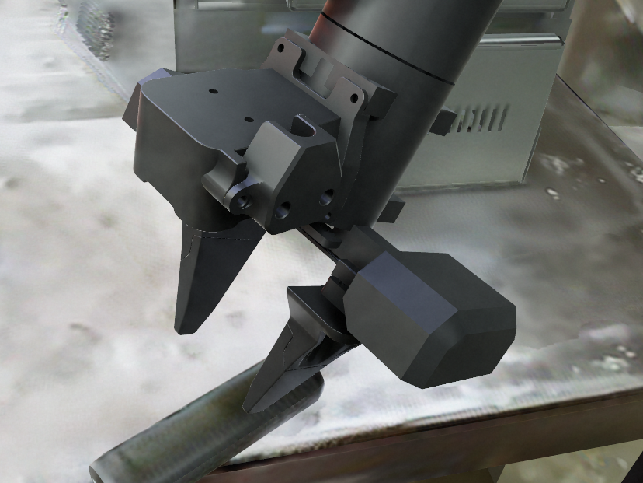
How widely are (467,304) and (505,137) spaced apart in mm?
279

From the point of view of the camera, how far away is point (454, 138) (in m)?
0.499

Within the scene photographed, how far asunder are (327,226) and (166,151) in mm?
87

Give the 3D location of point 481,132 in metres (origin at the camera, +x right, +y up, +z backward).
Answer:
(0.103, 0.070, -0.501)

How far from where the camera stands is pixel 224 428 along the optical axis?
1.131 feet

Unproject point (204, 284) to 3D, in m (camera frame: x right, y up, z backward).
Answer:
(-0.052, -0.019, -0.342)

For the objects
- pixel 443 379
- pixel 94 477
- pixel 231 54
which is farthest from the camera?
pixel 231 54

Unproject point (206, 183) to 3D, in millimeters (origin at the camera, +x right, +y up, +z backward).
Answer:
(-35, 18, -232)

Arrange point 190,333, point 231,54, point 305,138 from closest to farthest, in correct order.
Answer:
point 305,138
point 190,333
point 231,54

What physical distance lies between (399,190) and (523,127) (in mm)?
89

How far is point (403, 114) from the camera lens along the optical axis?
10.72 inches

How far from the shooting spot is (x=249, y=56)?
0.488m

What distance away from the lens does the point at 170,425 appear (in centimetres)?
34.3

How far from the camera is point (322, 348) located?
30.9 cm

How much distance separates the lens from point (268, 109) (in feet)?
0.835

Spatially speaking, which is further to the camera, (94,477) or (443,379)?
(94,477)

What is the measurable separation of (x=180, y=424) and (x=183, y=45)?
246 mm

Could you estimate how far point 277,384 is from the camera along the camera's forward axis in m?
0.309

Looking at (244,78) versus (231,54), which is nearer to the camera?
(244,78)

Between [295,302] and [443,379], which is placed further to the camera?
[295,302]

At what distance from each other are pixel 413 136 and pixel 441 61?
2.9 cm

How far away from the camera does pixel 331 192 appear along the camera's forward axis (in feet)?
0.797

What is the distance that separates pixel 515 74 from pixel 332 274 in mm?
247
